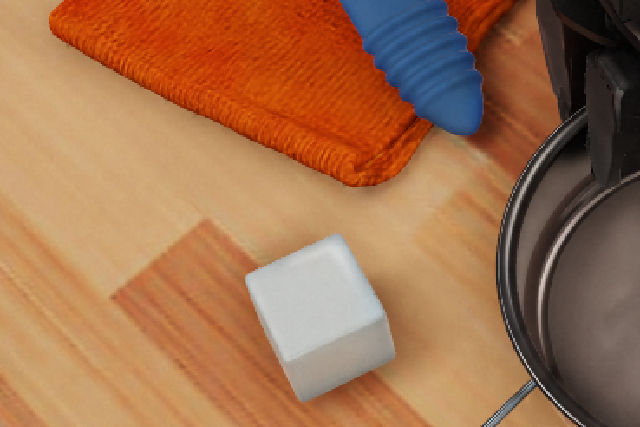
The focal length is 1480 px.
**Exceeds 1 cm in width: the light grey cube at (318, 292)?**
Yes.

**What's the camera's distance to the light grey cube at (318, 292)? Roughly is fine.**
33 cm.

